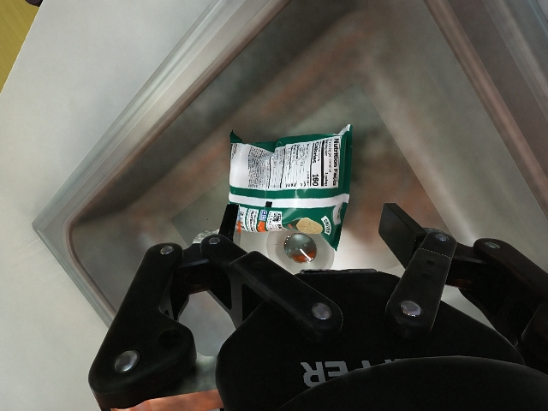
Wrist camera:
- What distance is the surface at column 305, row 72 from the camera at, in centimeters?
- 26.5cm.
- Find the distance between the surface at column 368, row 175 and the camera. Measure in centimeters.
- 29.0cm.
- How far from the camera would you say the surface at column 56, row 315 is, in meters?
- 0.388m.
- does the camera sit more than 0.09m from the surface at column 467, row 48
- Yes.
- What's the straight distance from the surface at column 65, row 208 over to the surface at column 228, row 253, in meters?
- 0.292m.
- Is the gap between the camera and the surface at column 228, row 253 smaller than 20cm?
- Yes.
